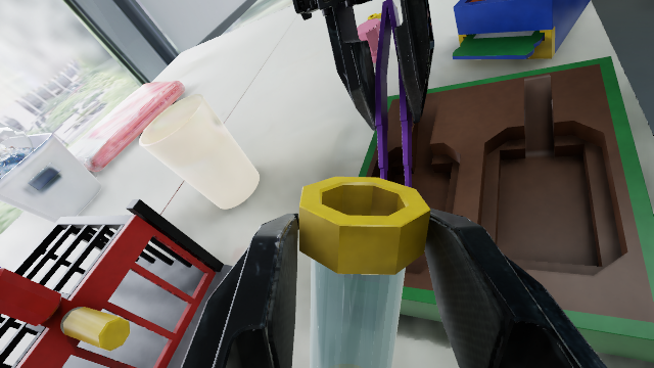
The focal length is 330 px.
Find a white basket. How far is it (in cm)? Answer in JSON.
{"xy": [37, 178], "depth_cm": 40.3}
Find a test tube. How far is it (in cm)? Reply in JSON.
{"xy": [351, 229], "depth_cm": 7.8}
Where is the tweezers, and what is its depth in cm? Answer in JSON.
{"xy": [380, 89], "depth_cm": 19.9}
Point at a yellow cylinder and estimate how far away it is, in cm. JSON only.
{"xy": [102, 334], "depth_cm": 14.9}
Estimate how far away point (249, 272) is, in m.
0.07
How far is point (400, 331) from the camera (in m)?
0.17
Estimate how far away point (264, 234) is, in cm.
7.8
